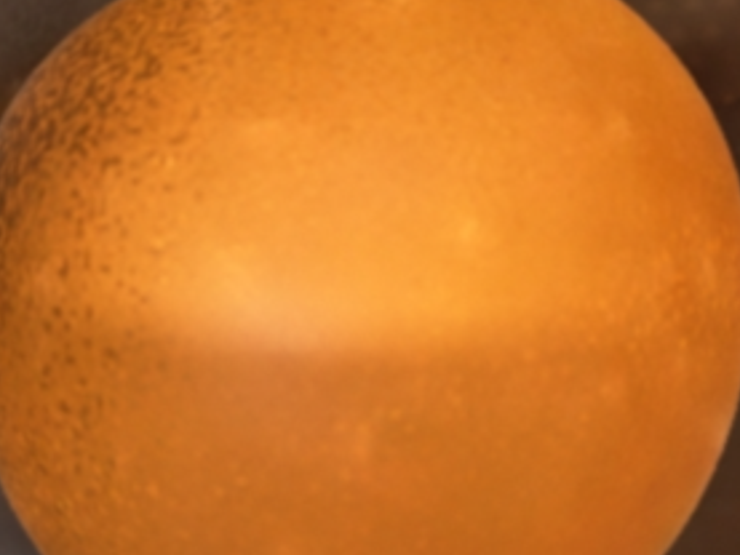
[request] From this vantage point, how far off is the orange bun at (276, 270)? I need it in centimeters. Roughly is fine.
[reply] 14
[request] Depth of point (201, 518) from the viewer? I need it in centimeters. Roughly is fine.
[reply] 14
[request] depth from camera for point (289, 468)
I need it in centimeters. Roughly is fine.
[reply] 14
[request] What distance is point (565, 374) from the camera at? I need it in centimeters. Roughly is fine.
[reply] 14
[request] Taking depth into account, what's the distance between point (516, 118) and point (174, 180)? I need it in centimeters. Roughly is fine.
[reply] 4
[request] distance camera point (647, 524)
I need it in centimeters. Roughly is fine.
[reply] 16
[request] Determine the distance from the orange bun at (276, 270) to point (733, 260). I need it in centimeters. Roughly is fine.
[reply] 5
